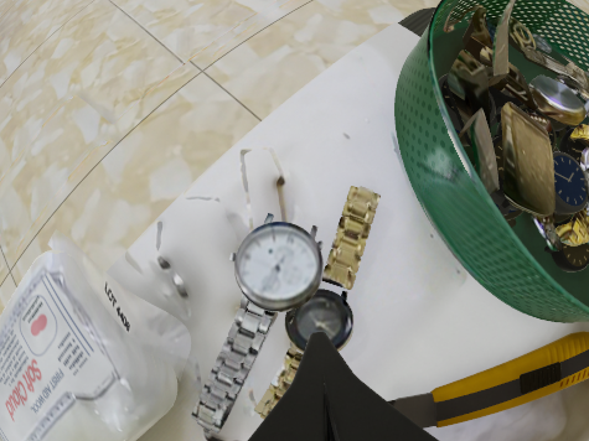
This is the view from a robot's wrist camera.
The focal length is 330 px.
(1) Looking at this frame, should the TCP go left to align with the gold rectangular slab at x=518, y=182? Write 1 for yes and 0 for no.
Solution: 0
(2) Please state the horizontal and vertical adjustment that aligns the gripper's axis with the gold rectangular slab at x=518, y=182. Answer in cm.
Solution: It's 9.2 centimeters right and 4.8 centimeters up in the gripper's frame.
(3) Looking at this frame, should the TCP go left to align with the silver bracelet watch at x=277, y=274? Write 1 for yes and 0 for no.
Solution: 1
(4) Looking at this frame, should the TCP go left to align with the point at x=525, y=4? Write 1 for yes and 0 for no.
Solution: 0
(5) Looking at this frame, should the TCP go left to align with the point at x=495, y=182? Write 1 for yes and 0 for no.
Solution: 0
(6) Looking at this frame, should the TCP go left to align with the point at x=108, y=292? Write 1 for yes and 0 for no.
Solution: 1
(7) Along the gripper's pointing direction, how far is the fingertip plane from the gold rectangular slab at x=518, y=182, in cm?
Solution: 3.5 centimeters along the approach axis.
